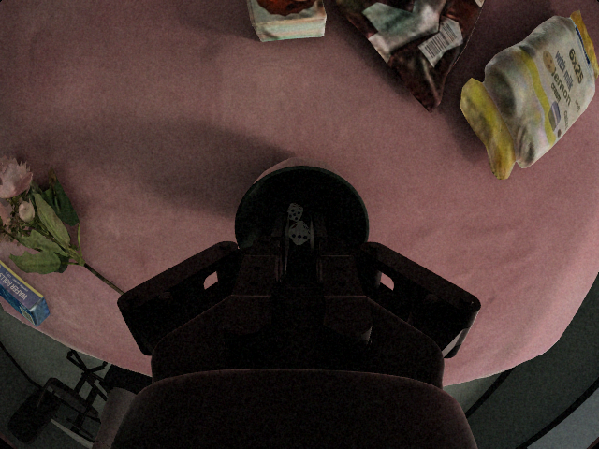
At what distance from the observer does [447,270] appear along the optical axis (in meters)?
0.239

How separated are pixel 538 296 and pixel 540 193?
7.56 inches

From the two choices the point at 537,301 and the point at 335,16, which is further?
the point at 537,301

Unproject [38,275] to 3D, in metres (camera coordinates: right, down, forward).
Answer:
(-0.427, 0.084, 0.259)

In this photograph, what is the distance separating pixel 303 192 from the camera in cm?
20.2

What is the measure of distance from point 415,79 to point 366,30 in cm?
5.1

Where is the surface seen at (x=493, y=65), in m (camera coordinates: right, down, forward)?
(0.153, -0.125, 0.134)

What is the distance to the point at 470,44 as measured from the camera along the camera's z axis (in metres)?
0.147

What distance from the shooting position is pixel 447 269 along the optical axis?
0.238 m

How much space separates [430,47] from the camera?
140mm

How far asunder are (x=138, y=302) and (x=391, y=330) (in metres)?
0.082

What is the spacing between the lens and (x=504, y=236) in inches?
8.69

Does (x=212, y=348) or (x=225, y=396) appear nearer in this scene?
(x=225, y=396)

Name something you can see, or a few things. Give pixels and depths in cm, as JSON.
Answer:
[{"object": "blue biscuit box", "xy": [28, 296], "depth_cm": 25.2}, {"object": "white die", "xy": [298, 230], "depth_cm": 15.3}]

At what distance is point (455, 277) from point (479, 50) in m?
0.231

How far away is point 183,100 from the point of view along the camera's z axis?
0.173 meters

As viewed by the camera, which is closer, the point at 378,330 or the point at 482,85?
the point at 378,330

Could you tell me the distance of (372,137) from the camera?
187 mm
